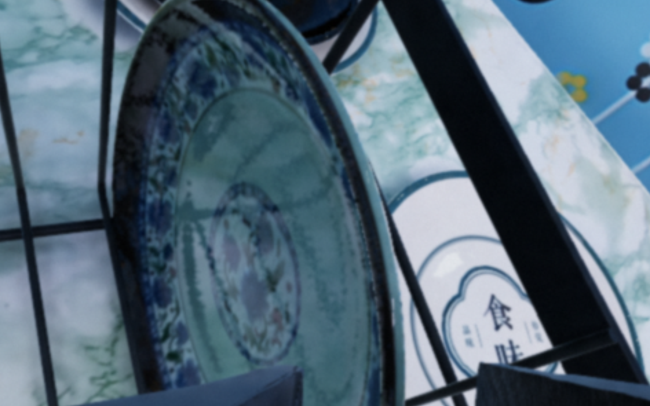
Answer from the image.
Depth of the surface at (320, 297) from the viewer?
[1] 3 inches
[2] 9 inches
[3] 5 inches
[3]
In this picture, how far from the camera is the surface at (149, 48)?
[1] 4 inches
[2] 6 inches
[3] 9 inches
[2]
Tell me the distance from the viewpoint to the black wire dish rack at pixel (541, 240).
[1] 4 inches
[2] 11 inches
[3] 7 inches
[1]
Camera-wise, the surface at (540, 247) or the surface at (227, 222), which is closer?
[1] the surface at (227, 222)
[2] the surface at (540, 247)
[2]
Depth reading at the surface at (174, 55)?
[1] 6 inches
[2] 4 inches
[1]
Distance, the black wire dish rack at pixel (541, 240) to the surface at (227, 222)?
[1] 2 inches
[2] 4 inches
[2]
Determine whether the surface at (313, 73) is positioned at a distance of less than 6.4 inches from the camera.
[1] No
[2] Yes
[2]
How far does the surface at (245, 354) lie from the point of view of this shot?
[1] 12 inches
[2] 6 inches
[2]
